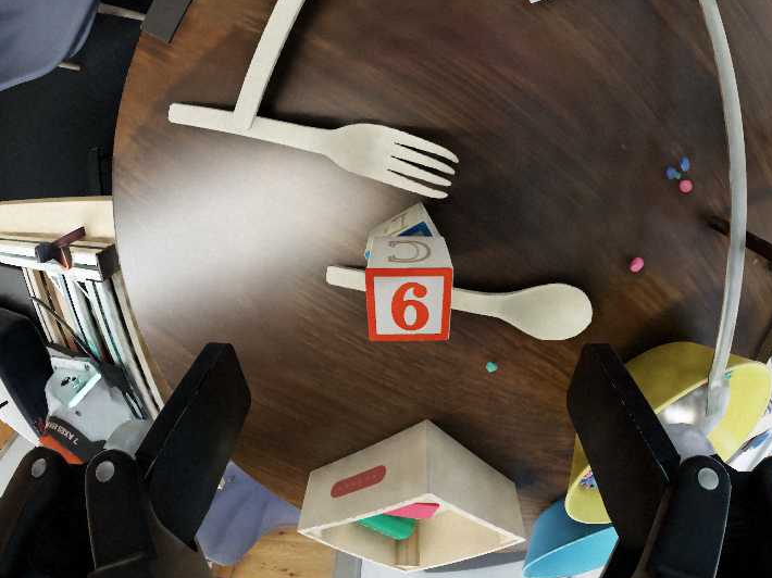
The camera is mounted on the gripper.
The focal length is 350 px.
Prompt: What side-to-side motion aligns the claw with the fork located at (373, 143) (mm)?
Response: It's 17 millimetres left.

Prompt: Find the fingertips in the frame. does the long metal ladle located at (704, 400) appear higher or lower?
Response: In the frame, the long metal ladle located at (704, 400) appears lower than the fingertips.

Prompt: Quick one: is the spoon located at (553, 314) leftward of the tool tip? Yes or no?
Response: no

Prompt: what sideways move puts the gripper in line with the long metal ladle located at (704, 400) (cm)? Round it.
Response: My estimate is 15 centimetres right.

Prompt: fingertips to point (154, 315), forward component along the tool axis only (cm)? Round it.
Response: 9 centimetres from the fingertips.

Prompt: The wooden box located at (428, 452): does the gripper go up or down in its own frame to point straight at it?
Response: The gripper should go down.

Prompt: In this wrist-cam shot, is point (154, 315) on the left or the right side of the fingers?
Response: Left for point (154, 315).

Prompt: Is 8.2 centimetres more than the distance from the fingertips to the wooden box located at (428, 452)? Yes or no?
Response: no

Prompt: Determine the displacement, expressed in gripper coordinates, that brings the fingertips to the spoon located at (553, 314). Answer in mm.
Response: It's 81 millimetres right, 48 millimetres down and 86 millimetres forward in the gripper's frame.

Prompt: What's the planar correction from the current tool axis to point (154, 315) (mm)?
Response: The alignment correction needed for point (154, 315) in the gripper frame is 180 millimetres left and 55 millimetres down.

